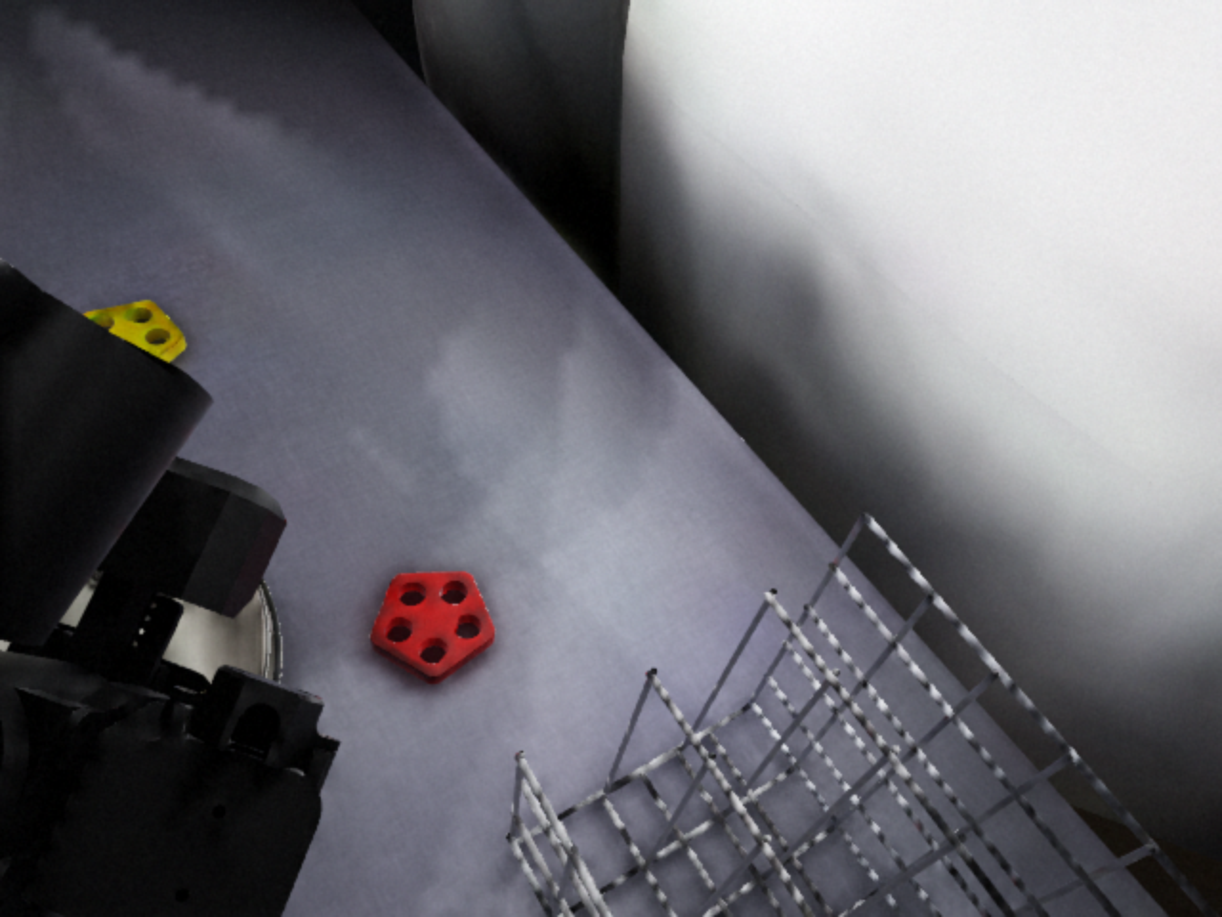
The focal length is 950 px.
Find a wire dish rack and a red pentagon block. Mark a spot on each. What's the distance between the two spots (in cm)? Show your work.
Wire dish rack: pixel (932, 856), depth ≈ 28.0 cm
Red pentagon block: pixel (428, 625), depth ≈ 41.6 cm
Gap across the image ≈ 18.0 cm
Depth gap = 41.6 − 28.0 = 13.6 cm
Straight-line distance = √(gap across the image² + depth gap²) = √(18.0² + 13.6²) = 22.6 cm
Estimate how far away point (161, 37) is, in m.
0.673
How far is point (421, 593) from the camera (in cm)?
43.5
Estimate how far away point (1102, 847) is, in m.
0.409
